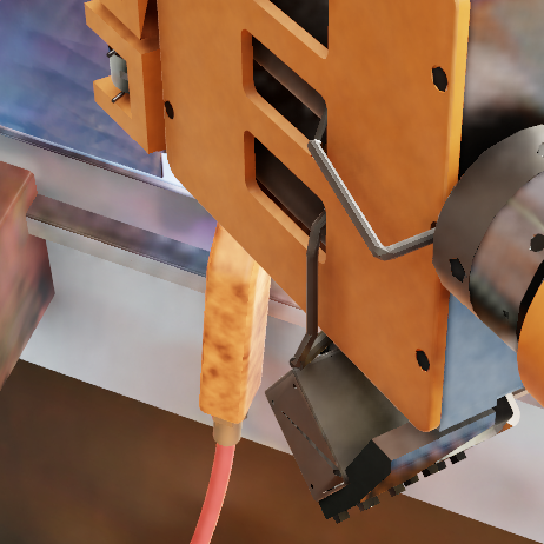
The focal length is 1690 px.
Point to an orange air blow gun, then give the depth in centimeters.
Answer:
(246, 304), 67.8 centimeters

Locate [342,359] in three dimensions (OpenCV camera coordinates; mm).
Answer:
(17, 21, 409)

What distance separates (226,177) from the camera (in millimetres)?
426

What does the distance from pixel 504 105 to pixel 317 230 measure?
0.236ft

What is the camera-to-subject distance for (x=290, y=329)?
2.458ft

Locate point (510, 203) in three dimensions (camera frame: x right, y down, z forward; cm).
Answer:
(4.6, -1.3, 32.4)

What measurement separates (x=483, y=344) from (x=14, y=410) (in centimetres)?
63.5

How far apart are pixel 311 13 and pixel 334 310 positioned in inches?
2.73

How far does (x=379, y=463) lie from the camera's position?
1.249 ft

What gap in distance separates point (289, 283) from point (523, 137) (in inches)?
3.88

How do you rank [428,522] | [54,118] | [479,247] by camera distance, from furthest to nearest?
[428,522] > [54,118] > [479,247]

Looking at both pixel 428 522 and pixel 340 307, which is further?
pixel 428 522

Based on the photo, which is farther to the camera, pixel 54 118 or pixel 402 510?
pixel 402 510

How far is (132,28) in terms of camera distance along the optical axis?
0.43m

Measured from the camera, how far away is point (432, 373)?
0.37m

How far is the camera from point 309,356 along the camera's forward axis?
0.41 m

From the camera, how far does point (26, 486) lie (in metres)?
1.05

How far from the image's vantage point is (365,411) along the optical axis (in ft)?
1.34
